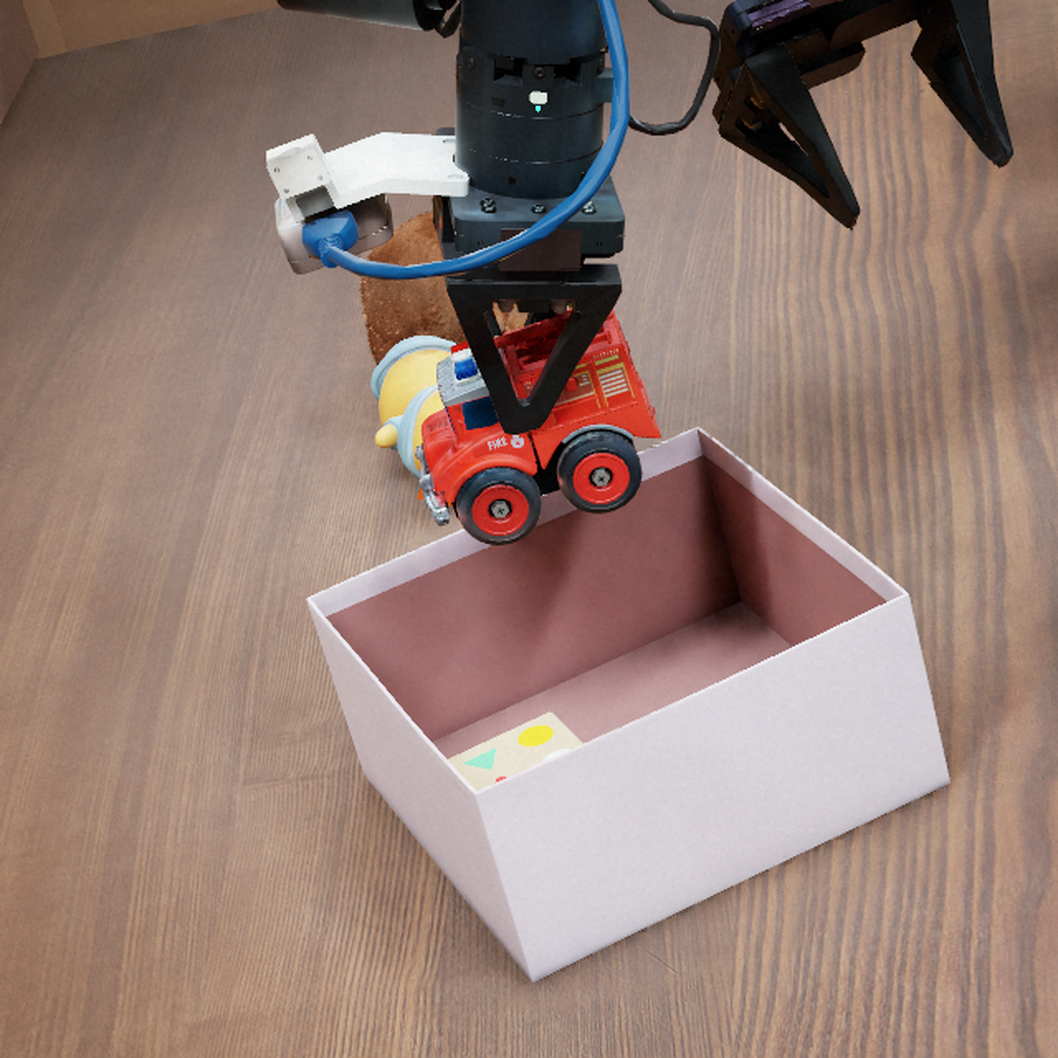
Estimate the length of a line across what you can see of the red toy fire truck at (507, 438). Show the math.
Real span ≈ 9.9 cm
Endpoints: (416, 459), (651, 405)
Span in the image = √((651 - 416)² + (459 - 405)²) = 241 px
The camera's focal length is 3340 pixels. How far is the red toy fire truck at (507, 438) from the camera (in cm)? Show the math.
Distance from the camera = focal length · real span / span in the image = 3340 · 9.9 / 241 = 137.2 cm
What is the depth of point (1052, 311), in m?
1.656
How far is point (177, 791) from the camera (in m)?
1.473
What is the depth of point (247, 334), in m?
1.863
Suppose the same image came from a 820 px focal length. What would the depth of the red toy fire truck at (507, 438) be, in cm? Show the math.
Distance from the camera = focal length · real span / span in the image = 820 · 9.9 / 241 = 33.7 cm
